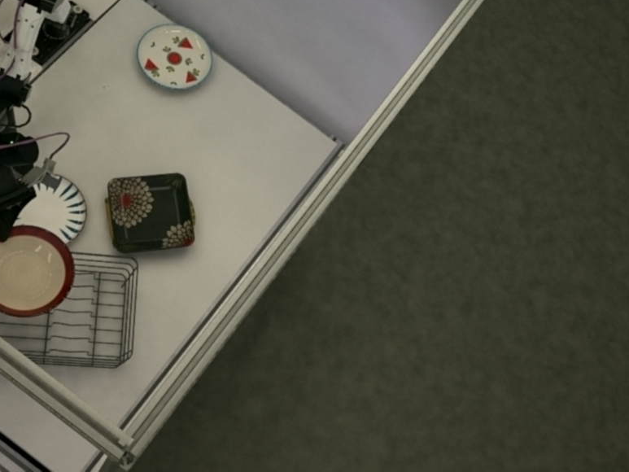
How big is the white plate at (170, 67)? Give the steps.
Real size: about 20.2 cm
Opposite edges: (136, 56), (212, 56)
Size in the image = 212 - 136 = 76 px
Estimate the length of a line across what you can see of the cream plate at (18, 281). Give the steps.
Real size: about 20.1 cm
Opposite edges: (24, 224), (24, 317)
Size in the image = 317 - 224 = 93 px
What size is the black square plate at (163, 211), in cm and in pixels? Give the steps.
Real size: about 19.3 cm
Opposite edges: (110, 217), (190, 208)
Size in the image = sqrt((190 - 110)^2 + (217 - 208)^2) = 81 px
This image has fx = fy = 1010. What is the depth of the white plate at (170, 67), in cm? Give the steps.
Distance from the camera = focal length * real size / size in the image = 1010 * 20.2 / 76 = 268.4 cm
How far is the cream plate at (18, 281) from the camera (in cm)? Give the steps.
Distance from the camera = focal length * real size / size in the image = 1010 * 20.1 / 93 = 218.3 cm
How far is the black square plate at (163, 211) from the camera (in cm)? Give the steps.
Distance from the camera = focal length * real size / size in the image = 1010 * 19.3 / 81 = 240.7 cm
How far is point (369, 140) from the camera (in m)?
1.553
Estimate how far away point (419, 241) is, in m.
3.578
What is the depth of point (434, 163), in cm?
374.0
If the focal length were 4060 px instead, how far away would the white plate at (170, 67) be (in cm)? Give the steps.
Distance from the camera = focal length * real size / size in the image = 4060 * 20.2 / 76 = 1079.1 cm
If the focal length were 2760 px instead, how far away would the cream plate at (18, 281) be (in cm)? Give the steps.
Distance from the camera = focal length * real size / size in the image = 2760 * 20.1 / 93 = 596.5 cm
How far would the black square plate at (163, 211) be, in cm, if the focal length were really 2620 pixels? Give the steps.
Distance from the camera = focal length * real size / size in the image = 2620 * 19.3 / 81 = 624.3 cm
